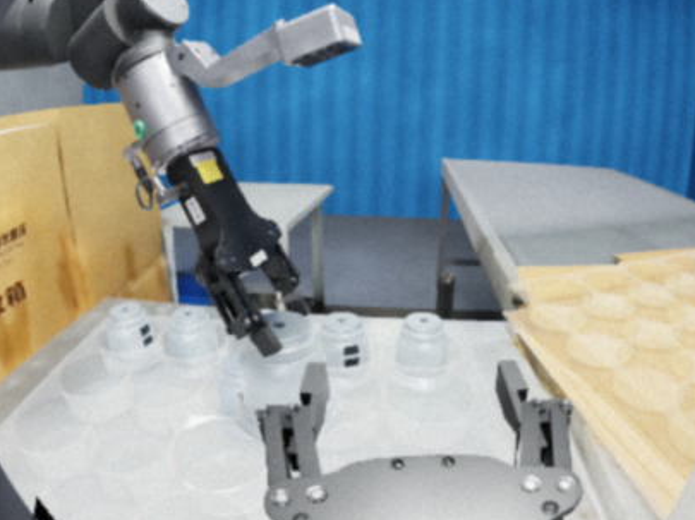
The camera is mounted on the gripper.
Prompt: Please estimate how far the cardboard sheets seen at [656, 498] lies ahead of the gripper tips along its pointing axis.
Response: Ignoring sideways offset, the cardboard sheets seen at [656, 498] are ahead of the fingertips along the approach axis by 67 mm.

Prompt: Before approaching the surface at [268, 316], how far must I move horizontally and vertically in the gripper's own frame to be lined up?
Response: The alignment correction needed for the surface at [268, 316] in the gripper's frame is 106 mm to the left and 63 mm down.

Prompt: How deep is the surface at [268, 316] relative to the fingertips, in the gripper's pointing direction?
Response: Moving straight along its axis, the tool tip reaches the level of the surface at [268, 316] after 157 mm.

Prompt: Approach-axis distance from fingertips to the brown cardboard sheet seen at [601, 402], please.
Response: The brown cardboard sheet seen at [601, 402] lies ahead of the gripper tips, along the gripper axis, by 223 mm.

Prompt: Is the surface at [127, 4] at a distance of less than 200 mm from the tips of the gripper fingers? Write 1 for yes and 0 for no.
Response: 0

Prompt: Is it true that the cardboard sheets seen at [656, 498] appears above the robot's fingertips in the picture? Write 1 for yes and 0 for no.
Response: 0.

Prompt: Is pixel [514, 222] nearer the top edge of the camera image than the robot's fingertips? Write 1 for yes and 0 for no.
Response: 1.

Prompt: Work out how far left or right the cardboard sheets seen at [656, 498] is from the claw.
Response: To line the gripper up with the cardboard sheets seen at [656, 498], it needs to move 232 mm to the right.

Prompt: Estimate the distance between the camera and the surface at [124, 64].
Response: Measured from the camera, the surface at [124, 64] is 263 mm away.

